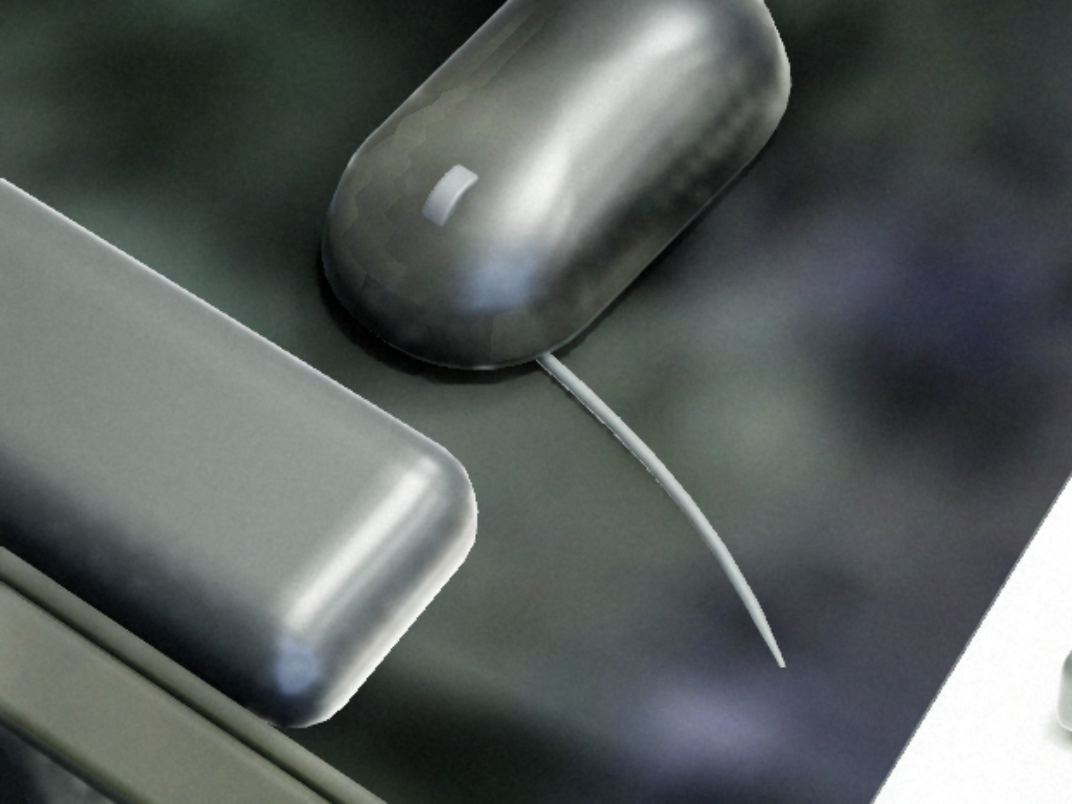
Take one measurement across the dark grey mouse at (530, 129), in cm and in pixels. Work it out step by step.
Real size ≈ 5.9 cm
Edges: (454, 53), (656, 255)
Size in pixels = √((656 − 454)² + (255 − 53)²) = 286 px
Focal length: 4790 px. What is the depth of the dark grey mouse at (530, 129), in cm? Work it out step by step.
Depth = focal length × real size ÷ size in pixels = 4790 × 5.9 ÷ 286 = 98.8 cm
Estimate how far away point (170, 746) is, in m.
0.44
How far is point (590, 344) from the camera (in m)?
0.98
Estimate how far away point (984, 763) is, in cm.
92.7
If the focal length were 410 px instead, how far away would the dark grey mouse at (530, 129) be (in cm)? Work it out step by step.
Depth = focal length × real size ÷ size in pixels = 410 × 5.9 ÷ 286 = 8.5 cm
